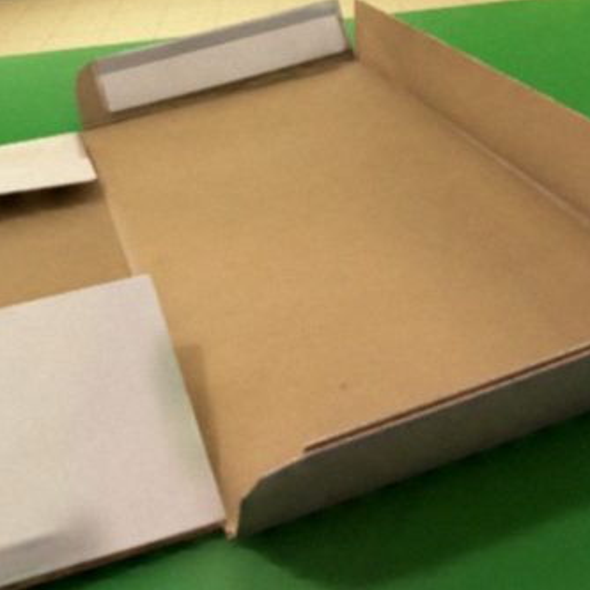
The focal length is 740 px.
[INFO] estimated 3D distance, the spot at pixel (355, 344) to the unfolded cardboard box at (224, 254): 83 millimetres.
[INFO] lens-to-spot at pixel (339, 534) distance: 232 millimetres.
[INFO] the unfolded cardboard box at (224, 254) depth: 340 millimetres.
[INFO] camera range to the spot at pixel (387, 289): 314 millimetres.
